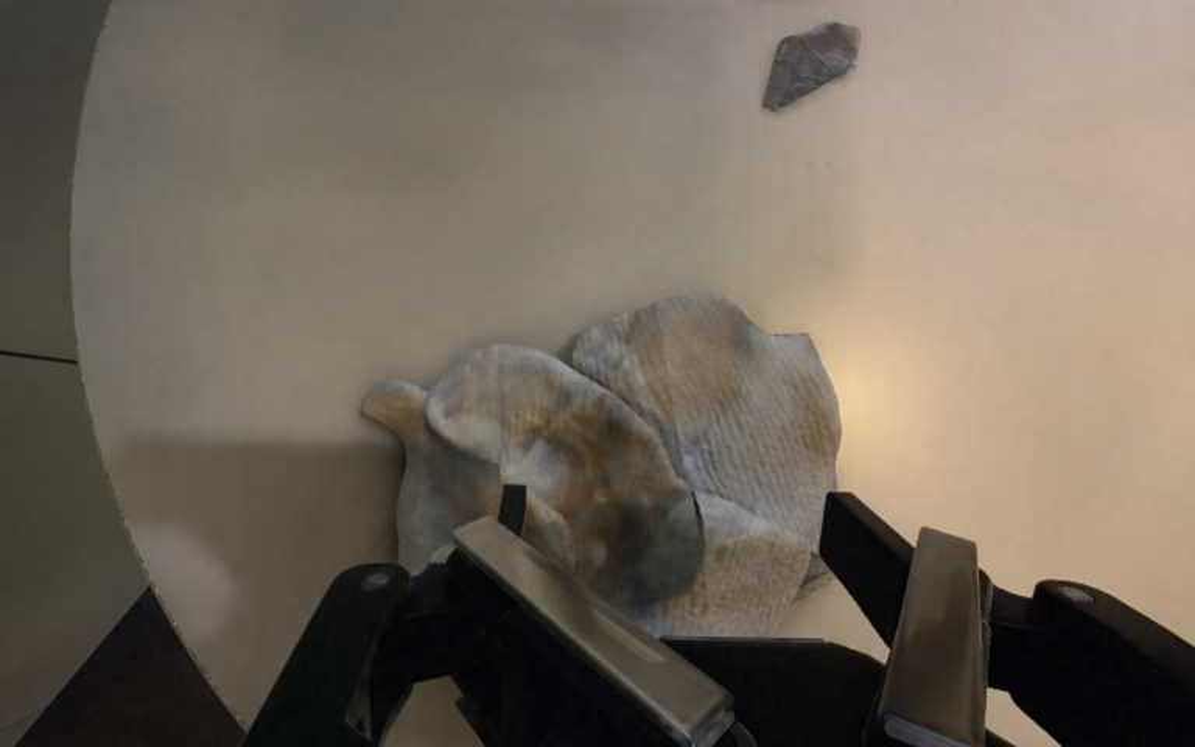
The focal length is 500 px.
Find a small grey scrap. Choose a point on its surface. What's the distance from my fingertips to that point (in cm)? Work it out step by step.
Where the fingertips would meet: at (672, 496), depth ≈ 16.2 cm
Small grey scrap: at (809, 55), depth ≈ 30.3 cm
Forward = object depth - fingertip depth = 30.3 - 16.2 = 14.1 cm
Right of the fingertips ≈ 10.4 cm
Down from the fingertips ≈ -23.1 cm
Total distance = √(forward² + right² + down²) = √(14.1² + 10.4² + (-23.1)²) = 29.0 cm
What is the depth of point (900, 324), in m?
0.29
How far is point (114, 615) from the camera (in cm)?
124.9
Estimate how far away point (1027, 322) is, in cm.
28.7
